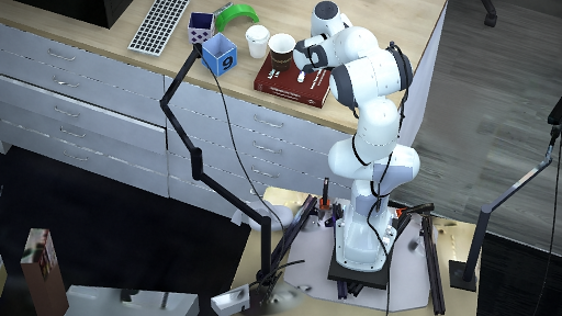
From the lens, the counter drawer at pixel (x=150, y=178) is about 4.33 m away.
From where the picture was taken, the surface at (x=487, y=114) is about 4.82 m away.
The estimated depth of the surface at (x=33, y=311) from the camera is 4.20 m.
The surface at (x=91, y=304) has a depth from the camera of 4.08 m.
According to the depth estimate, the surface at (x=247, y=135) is 3.89 m from the camera.
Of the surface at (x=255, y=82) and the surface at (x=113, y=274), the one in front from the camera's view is the surface at (x=255, y=82).
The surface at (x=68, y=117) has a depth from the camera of 4.21 m.
